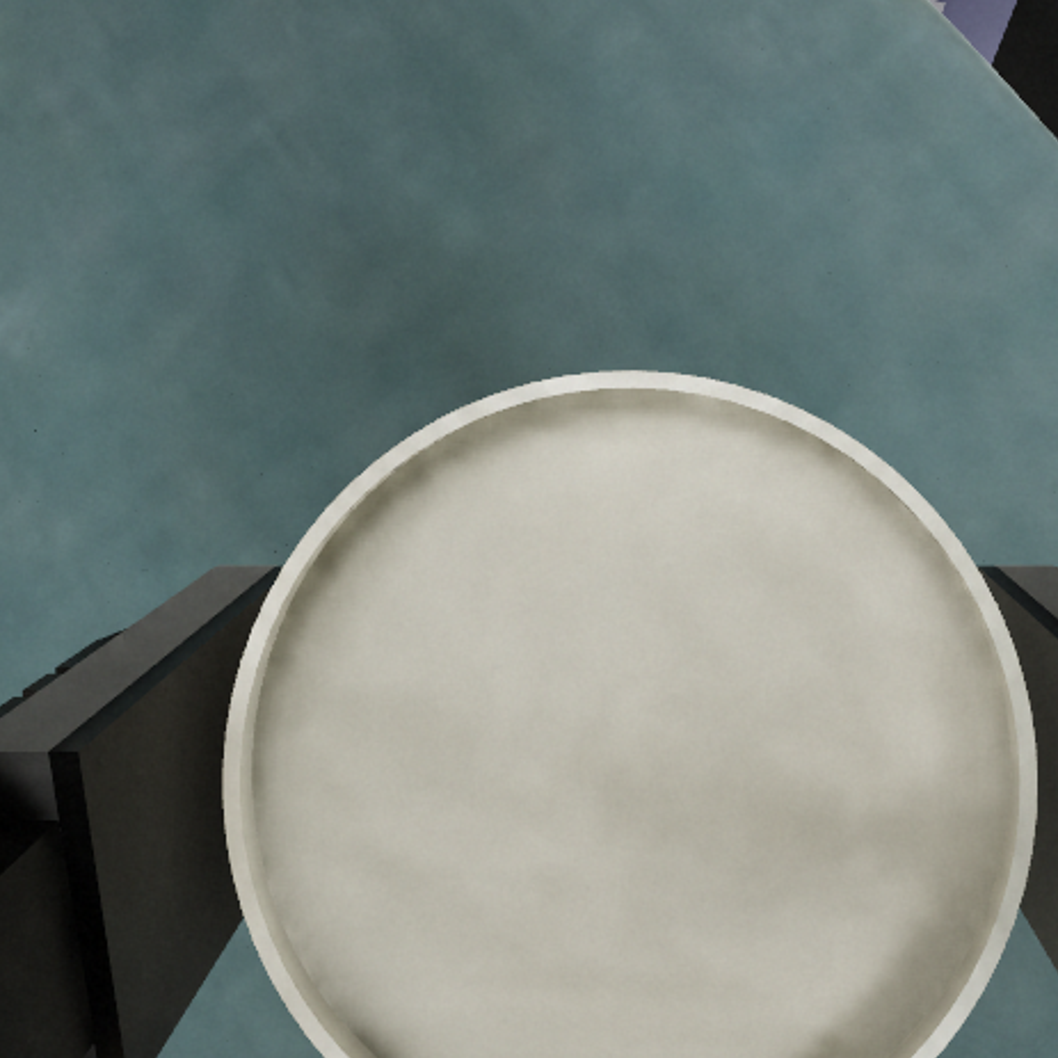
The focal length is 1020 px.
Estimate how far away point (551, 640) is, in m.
0.070
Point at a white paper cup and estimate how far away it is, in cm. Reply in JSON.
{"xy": [757, 766], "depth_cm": 6.9}
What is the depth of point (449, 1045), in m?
0.068
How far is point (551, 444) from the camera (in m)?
0.071
